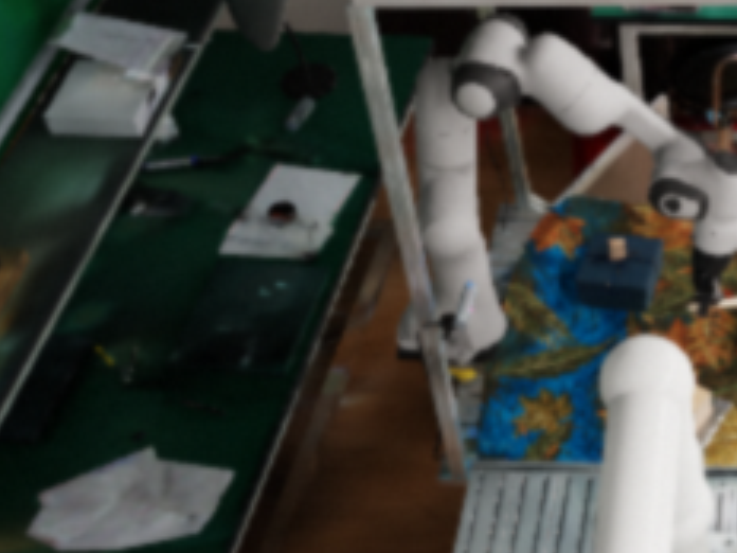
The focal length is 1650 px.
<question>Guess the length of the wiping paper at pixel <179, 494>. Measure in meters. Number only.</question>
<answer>0.37</answer>
